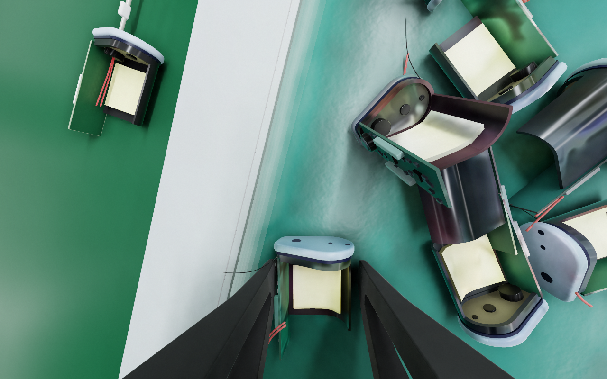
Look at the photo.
Operator: Need the closer of the electronic component located at <118, 87> and the black component located at <583, 109> to the camera. Reply in plain English.
Robot: The closer one is the black component.
Operator: camera to the point at <160, 294> distance pls
[cm] Round it. Reply in plain English.
Robot: That's 11 centimetres.
Operator: What's nearer the camera in this picture, the point at <582, 31> or the point at <26, 207>? Reply in plain English.
Robot: The closer one is the point at <582, 31>.
Operator: How far does the point at <438, 111> lie from the point of view of this shot? [cm] Round it. Reply in plain English.
Robot: About 8 centimetres.
Operator: How far back from the lens is the point at <538, 189>? [cm] Round it. Reply in plain English.
Robot: Looks like 9 centimetres.
Operator: dist the black component located at <583, 109> to the electronic component located at <118, 87>? [cm] Round it. Reply in plain English.
Robot: Close to 21 centimetres.
Operator: Kindly provide the distance between the point at <538, 189> and the point at <582, 31>. [cm] Round it. Reply in plain English.
Robot: Roughly 7 centimetres in a straight line.
